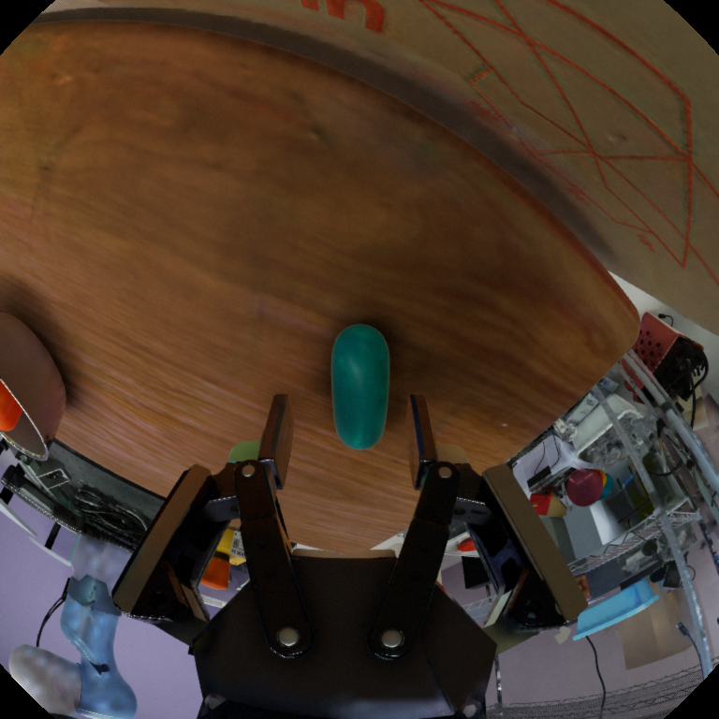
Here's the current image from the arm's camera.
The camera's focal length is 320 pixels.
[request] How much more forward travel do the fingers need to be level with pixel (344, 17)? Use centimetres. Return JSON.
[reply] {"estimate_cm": 2}
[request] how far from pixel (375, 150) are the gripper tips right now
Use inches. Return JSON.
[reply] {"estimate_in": 4}
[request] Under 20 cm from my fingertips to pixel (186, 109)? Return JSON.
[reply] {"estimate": true}
